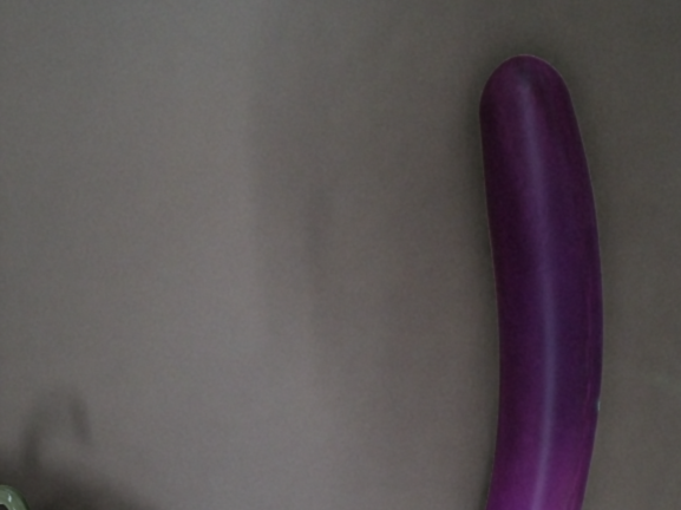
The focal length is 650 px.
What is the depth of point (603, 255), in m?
0.266
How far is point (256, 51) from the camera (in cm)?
24.8
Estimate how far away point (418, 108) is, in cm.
25.4
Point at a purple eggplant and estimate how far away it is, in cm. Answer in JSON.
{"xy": [525, 483], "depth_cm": 24.3}
